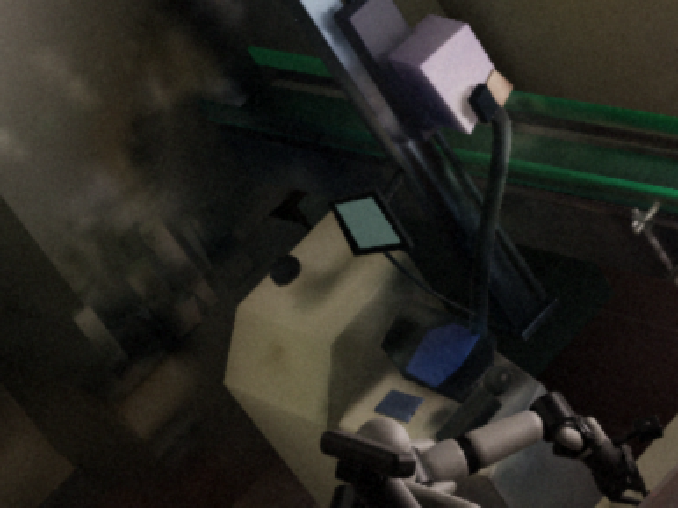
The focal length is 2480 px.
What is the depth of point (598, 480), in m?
4.037
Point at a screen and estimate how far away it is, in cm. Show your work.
Location: (360, 224)
Endpoints: (368, 190), (396, 251)
Span in pixels = √((396 − 368)² + (251 − 190)²) = 67 px
Physical span ≈ 12.6 cm
Depth = focal length × physical span ÷ span in pixels = 2480 × 12.6 ÷ 67 = 466.4 cm
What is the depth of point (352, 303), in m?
5.108
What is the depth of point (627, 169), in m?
4.813
